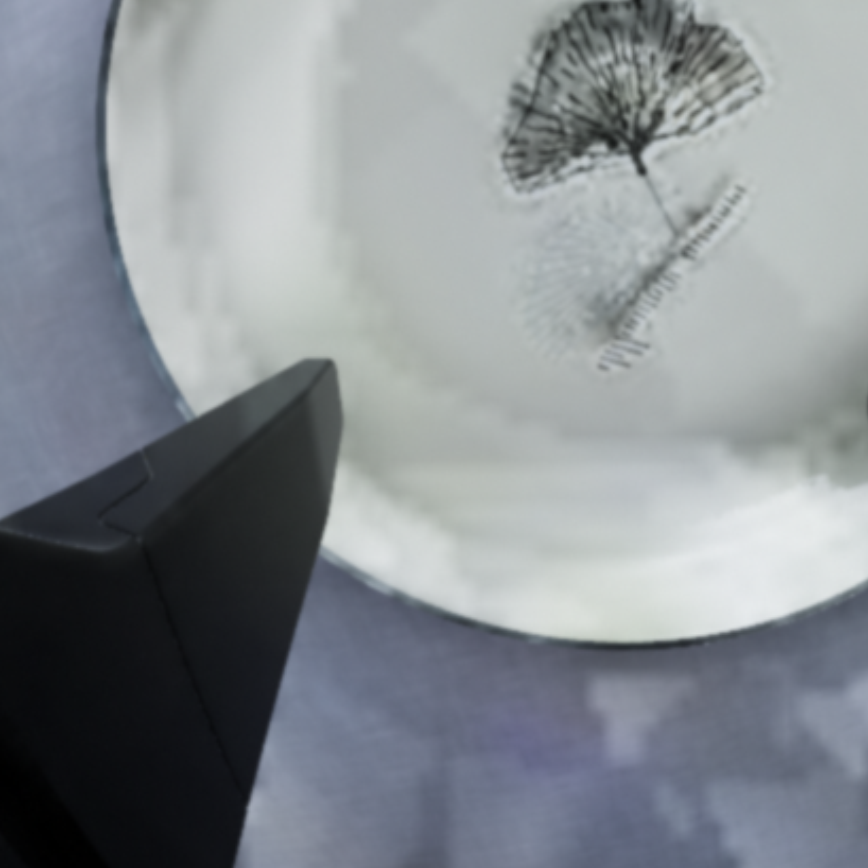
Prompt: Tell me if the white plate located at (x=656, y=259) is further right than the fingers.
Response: yes

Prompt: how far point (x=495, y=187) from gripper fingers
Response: 5 centimetres

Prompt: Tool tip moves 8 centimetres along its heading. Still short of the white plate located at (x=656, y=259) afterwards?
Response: no

